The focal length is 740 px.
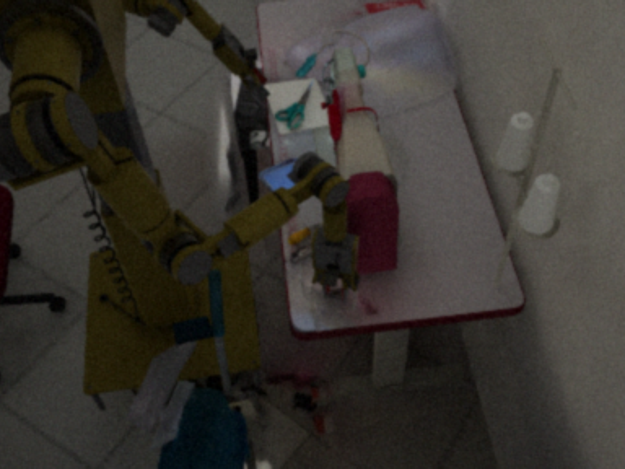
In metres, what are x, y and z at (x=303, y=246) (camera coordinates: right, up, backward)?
(-0.021, -0.030, -1.795)

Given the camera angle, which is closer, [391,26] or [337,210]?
[337,210]

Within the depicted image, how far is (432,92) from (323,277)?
0.778 m

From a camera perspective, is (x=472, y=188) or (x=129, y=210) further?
(x=472, y=188)

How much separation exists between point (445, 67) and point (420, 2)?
34.9cm

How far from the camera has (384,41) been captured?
2184mm

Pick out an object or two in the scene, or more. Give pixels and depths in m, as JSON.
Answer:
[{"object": "teal chair", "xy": [197, 443], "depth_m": 1.844}, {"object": "teal handled scissors", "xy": [293, 114], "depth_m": 2.056}]

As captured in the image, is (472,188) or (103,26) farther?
(472,188)

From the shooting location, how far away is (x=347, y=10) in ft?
7.774

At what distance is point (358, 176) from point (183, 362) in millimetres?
705

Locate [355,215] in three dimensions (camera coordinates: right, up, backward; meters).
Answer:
(0.093, 0.040, -1.590)

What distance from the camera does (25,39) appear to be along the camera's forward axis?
3.945 ft

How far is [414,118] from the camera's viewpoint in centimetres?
205.6

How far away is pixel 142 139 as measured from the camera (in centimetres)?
173.3

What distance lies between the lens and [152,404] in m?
1.841

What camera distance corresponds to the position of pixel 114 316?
2.235 meters

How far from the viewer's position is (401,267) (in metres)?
1.746

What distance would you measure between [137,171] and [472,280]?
0.863m
